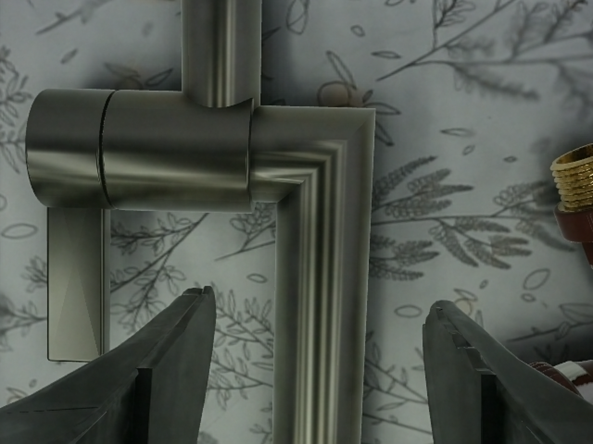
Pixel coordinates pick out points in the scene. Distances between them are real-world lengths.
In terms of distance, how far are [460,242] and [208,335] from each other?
0.09 m

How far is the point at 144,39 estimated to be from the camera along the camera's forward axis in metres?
0.20

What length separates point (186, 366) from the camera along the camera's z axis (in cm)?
12.3

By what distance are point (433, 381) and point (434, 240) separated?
0.247 ft

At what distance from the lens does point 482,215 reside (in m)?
0.20

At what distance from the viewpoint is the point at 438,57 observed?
19.6cm

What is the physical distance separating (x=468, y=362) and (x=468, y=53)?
0.12 meters

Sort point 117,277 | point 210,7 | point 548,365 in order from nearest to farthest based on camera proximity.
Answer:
point 210,7 < point 548,365 < point 117,277

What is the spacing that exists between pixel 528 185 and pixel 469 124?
26 millimetres

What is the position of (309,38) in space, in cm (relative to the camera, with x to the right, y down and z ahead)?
(0.4, -5.4, 19.7)

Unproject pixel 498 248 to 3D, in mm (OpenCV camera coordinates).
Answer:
(61, 8, 205)

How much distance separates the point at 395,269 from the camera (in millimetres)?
208

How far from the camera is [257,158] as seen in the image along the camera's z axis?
6.88 inches

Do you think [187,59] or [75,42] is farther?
[75,42]

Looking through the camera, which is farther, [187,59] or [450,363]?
[187,59]

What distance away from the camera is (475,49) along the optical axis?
19.5 cm

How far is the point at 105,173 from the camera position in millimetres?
174

